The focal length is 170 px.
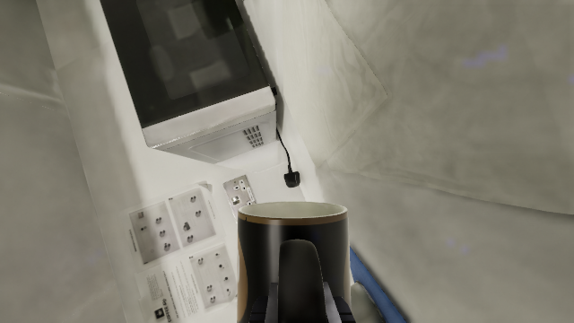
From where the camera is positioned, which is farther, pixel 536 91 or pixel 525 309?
pixel 525 309

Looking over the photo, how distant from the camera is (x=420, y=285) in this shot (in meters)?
0.127

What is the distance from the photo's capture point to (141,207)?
1.834 ft

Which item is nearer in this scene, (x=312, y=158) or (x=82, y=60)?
(x=312, y=158)

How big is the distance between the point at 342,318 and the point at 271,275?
0.146ft

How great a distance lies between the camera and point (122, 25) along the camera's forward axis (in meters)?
0.307

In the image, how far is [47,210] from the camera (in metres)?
0.440

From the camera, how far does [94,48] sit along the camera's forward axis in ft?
2.014

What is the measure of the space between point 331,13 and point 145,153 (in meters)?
0.709

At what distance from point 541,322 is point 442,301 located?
0.190 feet

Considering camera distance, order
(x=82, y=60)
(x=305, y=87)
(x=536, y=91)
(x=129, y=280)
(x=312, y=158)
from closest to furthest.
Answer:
(x=536, y=91) < (x=305, y=87) < (x=312, y=158) < (x=129, y=280) < (x=82, y=60)

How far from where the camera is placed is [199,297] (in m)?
0.538

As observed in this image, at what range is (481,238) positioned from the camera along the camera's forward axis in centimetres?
7.2

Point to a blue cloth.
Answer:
(388,315)

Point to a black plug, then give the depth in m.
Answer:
[290,178], 0.496 m

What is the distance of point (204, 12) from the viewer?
0.321 metres

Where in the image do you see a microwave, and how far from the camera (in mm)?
(190, 101), 299 mm

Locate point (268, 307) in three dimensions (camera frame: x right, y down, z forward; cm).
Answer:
(-0.7, 5.9, 6.8)

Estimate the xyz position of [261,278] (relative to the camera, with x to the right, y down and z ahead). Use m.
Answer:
(-0.015, 0.070, 0.101)

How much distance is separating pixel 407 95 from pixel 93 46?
1015 millimetres
